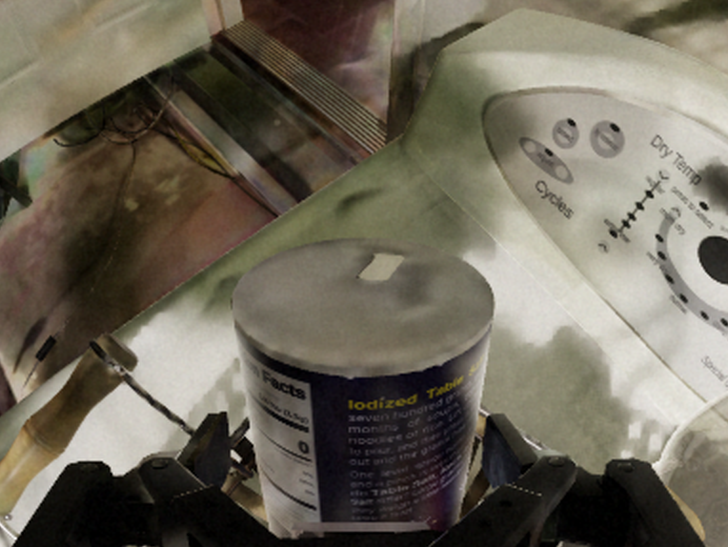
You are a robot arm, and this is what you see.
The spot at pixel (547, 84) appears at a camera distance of 30 cm.
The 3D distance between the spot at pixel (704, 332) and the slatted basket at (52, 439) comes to 35 cm.
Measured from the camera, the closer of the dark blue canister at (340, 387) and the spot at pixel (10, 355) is the dark blue canister at (340, 387).
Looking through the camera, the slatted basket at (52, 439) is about 18 cm away.
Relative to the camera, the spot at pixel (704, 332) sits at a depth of 28 cm.
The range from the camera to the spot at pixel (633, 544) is 10 cm.
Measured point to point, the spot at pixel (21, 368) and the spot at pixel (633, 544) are 152 cm apart.
